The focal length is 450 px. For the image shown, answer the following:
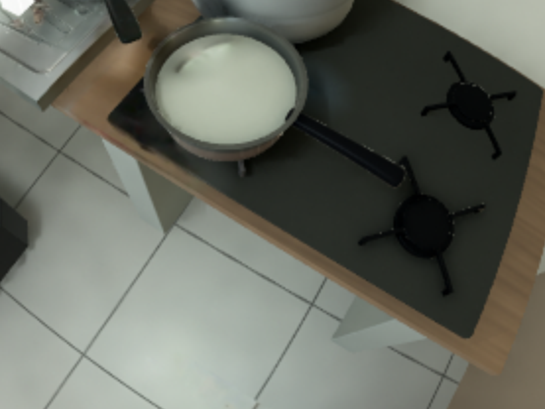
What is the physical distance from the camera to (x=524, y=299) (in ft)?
1.861

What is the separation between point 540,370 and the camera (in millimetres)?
927

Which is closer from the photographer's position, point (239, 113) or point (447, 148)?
point (239, 113)

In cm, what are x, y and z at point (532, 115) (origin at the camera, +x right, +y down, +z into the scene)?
(45.1, -13.9, 67.6)

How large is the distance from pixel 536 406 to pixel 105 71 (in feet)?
3.692

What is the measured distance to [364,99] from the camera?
0.646m

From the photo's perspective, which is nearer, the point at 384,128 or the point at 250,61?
the point at 250,61

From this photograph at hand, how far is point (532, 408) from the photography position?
34.06 inches

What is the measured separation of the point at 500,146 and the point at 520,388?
0.689m

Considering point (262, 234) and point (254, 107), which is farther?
point (262, 234)

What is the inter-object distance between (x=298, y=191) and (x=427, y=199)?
17.6 centimetres

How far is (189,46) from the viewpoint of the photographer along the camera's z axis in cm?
56.4

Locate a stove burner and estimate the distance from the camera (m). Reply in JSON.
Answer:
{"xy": [420, 215], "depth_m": 0.571}

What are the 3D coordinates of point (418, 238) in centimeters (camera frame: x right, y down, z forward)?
(18.8, 4.6, 55.9)

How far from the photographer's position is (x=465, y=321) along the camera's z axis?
54.2cm

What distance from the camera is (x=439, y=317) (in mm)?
541

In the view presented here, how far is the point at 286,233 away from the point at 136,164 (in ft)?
1.517

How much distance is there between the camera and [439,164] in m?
0.620
